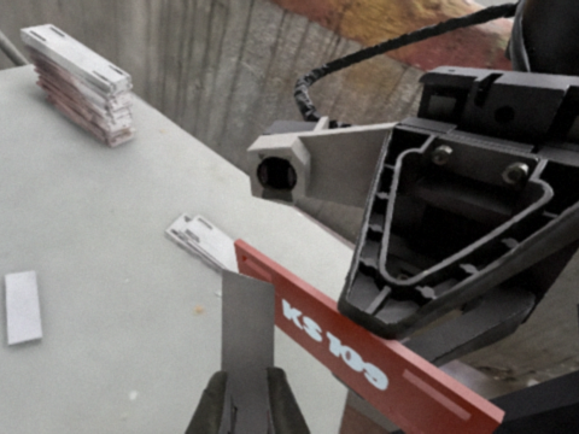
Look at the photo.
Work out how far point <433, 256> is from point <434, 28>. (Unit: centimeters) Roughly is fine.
About 16 cm.
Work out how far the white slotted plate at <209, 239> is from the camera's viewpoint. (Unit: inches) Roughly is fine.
About 10 in.
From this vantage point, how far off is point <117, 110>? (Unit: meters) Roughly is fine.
About 0.25 m.
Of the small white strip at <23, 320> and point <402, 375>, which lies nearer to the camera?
Point <402, 375>.
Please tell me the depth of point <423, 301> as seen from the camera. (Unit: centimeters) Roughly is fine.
About 8 cm.
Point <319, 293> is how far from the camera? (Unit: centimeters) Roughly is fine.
About 8 cm.
